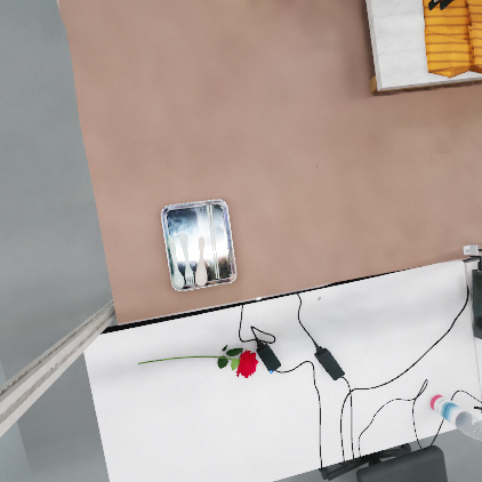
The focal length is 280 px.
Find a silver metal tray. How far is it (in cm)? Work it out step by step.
Pixel: (197, 223)
Edge pixels: (193, 202), (205, 287)
Size in the image = sqrt((205 - 193)**2 + (287 - 202)**2) = 86 px
Real size ~ 25.7 cm
Depth = focal length * real size / size in the image = 280 * 25.7 / 86 = 83.7 cm
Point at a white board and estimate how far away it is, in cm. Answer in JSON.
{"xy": [398, 63], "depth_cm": 81.8}
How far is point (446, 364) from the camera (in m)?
0.980
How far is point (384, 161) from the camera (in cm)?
91.2
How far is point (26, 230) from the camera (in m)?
1.428
